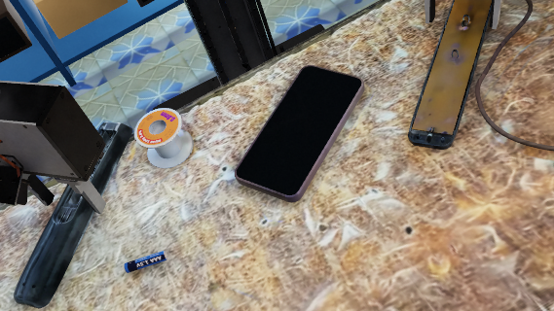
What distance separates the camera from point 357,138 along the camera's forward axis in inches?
26.62

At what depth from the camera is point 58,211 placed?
0.696 metres

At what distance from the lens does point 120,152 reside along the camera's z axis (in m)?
0.737

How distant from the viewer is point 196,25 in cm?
139.9

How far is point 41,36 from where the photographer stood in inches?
87.41

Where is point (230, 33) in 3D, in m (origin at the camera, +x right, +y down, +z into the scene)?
(-0.106, -0.276, 1.485)

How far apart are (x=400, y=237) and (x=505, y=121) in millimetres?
160

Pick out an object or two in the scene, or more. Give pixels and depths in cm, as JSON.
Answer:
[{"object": "brown power cord", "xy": [539, 145], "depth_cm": 61.0}, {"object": "solder wire reel", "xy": [177, 145], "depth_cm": 71.1}, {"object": "black phone", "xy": [277, 149], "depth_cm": 67.6}, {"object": "dark remote control", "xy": [42, 288], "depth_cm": 64.3}, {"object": "brown circuit board", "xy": [447, 83], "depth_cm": 67.8}]

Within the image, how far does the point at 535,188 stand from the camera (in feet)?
1.959

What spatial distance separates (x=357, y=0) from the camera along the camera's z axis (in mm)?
2348

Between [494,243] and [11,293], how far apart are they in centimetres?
47.1

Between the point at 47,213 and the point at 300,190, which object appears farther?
the point at 47,213

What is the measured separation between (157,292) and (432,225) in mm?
265

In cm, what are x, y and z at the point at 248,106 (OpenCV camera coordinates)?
(-3.2, -5.5, 73.8)

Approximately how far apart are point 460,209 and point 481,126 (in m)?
0.096

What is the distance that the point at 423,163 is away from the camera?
25.19 inches

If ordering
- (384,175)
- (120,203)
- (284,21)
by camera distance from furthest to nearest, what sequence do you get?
(284,21)
(120,203)
(384,175)

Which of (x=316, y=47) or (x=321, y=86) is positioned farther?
(x=316, y=47)
